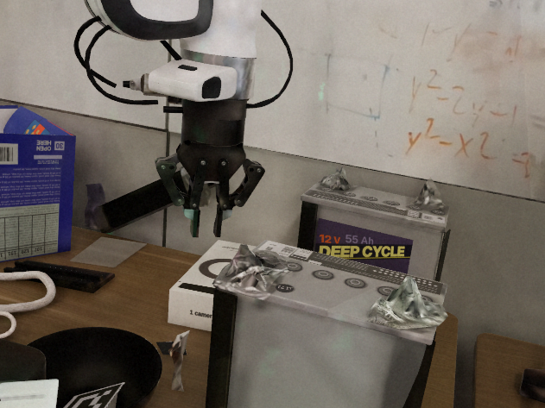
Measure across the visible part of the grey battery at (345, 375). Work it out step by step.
Actual size ≈ 22.2 cm
Edge pixels: (210, 340), (423, 396)
Size in pixels = √((423 - 210)² + (396 - 340)²) = 220 px
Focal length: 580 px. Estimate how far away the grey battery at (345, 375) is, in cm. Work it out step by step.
Distance from the camera = focal length × actual size / size in pixels = 580 × 22.2 / 220 = 58.5 cm
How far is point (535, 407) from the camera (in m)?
0.804
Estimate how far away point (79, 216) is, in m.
1.257
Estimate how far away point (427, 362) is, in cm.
54.6
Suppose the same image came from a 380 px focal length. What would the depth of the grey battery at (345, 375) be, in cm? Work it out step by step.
Distance from the camera = focal length × actual size / size in pixels = 380 × 22.2 / 220 = 38.3 cm
